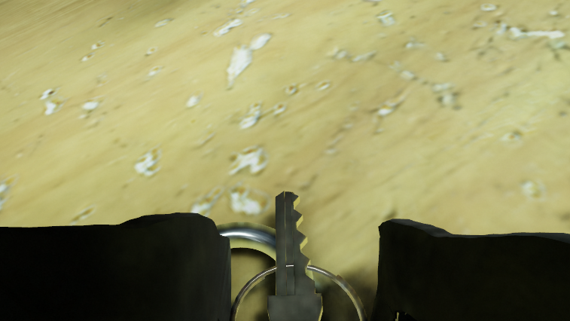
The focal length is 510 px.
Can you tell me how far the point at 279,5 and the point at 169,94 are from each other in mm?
47

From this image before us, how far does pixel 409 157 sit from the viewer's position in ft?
0.349

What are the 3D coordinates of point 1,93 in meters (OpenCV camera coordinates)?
(-0.089, -0.021, 0.160)

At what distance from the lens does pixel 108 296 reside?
2.9 centimetres

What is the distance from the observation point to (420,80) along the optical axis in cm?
12.2

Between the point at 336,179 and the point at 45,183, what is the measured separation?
72mm

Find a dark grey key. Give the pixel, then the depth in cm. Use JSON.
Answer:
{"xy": [298, 305], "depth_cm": 8.1}

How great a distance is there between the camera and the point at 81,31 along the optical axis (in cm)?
17.7

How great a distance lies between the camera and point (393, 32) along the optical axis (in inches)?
5.43

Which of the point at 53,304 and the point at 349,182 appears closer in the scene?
the point at 53,304

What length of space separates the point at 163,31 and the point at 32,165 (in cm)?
6.0

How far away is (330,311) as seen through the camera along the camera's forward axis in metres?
0.087

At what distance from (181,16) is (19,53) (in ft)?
0.191

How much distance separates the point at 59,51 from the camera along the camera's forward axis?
6.72 inches

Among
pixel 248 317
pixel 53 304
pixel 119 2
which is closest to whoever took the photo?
pixel 53 304

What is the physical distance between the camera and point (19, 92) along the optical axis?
15.8 cm

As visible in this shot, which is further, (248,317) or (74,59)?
(74,59)

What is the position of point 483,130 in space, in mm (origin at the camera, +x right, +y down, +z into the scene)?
(42, -6, 107)
